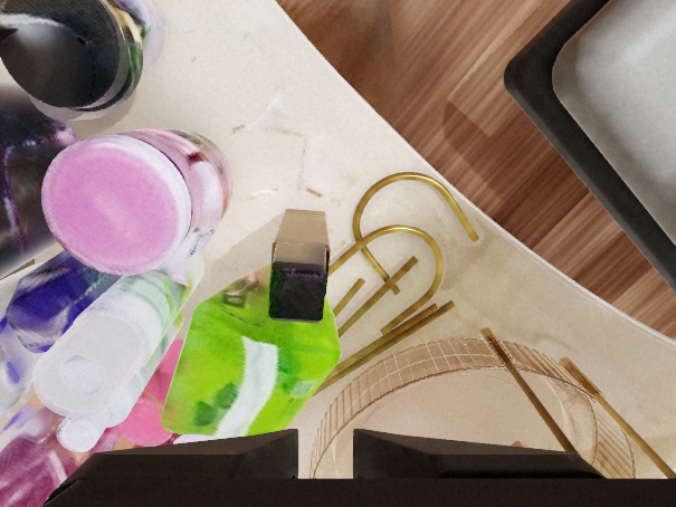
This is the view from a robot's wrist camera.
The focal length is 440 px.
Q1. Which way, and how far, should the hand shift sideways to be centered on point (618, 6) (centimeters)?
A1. 25 centimeters right

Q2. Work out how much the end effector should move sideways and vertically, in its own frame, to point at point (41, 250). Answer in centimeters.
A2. 16 centimeters left / 5 centimeters up

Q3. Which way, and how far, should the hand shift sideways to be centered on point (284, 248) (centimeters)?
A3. 2 centimeters left

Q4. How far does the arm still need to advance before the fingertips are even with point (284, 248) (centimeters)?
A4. ~11 centimeters

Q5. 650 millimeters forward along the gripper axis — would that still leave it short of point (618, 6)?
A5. nope

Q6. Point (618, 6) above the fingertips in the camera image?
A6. yep

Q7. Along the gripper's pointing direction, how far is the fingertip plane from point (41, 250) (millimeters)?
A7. ~140 millimeters

